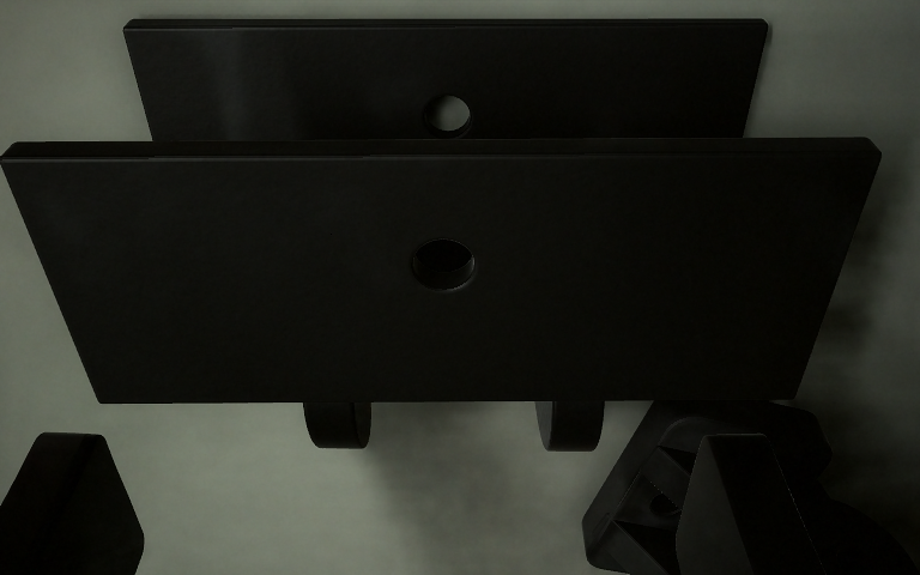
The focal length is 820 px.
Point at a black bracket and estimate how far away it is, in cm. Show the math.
Position in the image: (551, 284)
Edge pixels: (30, 236), (853, 234)
Size in pixels = √((853 - 30)² + (236 - 234)²) = 823 px
True size ≈ 7.5 cm
Depth = focal length × true size / size in pixels = 820 × 7.5 / 823 = 7.5 cm
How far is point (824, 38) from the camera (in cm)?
9.9
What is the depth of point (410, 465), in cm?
14.8
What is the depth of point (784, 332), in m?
0.083
